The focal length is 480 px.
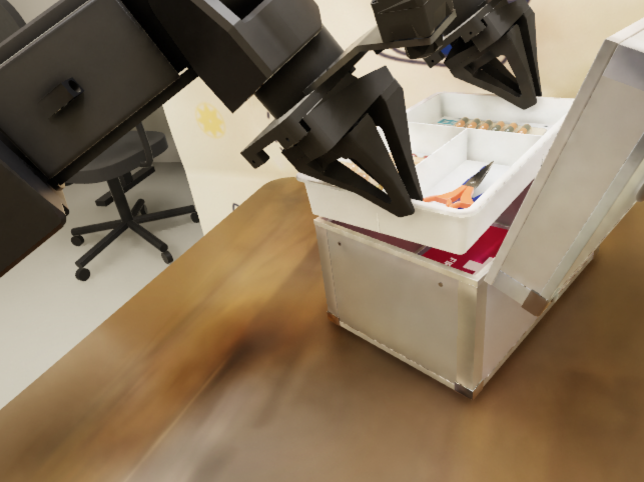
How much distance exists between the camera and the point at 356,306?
1.440ft

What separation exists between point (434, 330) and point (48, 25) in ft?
1.078

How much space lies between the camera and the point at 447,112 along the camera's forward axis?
1.685ft

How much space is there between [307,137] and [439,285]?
0.529ft

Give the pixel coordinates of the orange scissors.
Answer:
[470, 185]

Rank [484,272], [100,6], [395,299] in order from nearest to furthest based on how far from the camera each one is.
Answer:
[100,6] → [484,272] → [395,299]

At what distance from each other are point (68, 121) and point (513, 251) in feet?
0.898

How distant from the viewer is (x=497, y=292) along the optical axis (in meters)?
0.354

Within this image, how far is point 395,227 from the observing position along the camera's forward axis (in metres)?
0.335

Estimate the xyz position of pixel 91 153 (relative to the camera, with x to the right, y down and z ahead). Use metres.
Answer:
(-0.141, -0.054, 0.287)

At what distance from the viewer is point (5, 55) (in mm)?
258

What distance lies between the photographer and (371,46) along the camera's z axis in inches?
8.74

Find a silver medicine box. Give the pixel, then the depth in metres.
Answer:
[639, 69], 0.204 metres

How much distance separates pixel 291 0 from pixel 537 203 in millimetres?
171

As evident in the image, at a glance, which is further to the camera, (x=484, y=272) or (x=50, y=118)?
(x=484, y=272)

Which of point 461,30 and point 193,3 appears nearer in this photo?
point 193,3

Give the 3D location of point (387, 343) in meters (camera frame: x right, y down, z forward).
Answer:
(0.058, 0.092, 0.430)

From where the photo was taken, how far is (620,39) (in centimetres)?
20.9

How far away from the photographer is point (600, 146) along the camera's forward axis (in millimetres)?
230
